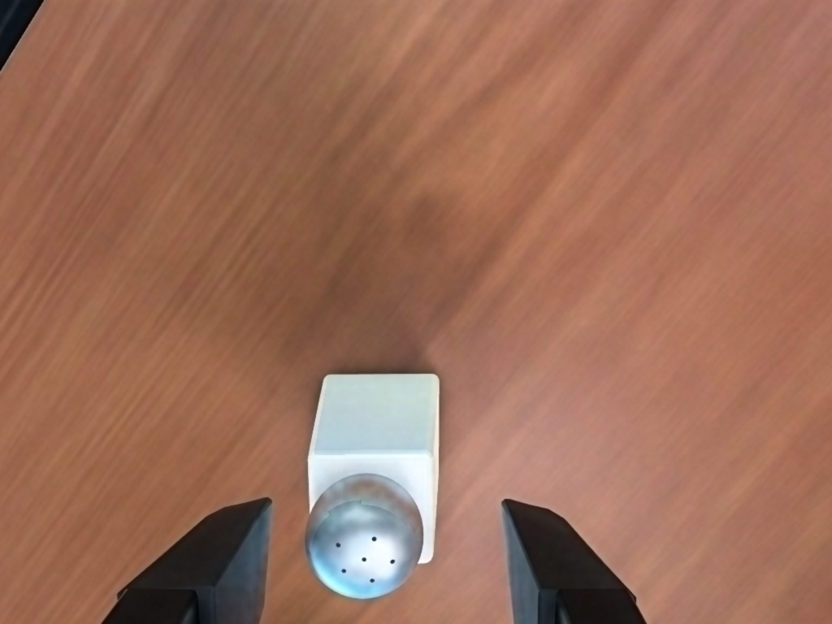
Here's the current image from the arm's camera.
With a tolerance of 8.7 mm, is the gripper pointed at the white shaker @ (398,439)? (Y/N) N
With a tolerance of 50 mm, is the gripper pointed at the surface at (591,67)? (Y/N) N
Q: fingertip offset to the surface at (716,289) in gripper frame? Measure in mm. 101 to the right / 49 up / 62 forward
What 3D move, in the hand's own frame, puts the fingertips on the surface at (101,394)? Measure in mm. 94 to the left / 15 up / 60 forward
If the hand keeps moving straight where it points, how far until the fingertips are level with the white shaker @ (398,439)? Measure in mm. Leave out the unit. 13
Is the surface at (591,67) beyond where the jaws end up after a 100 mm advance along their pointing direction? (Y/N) N
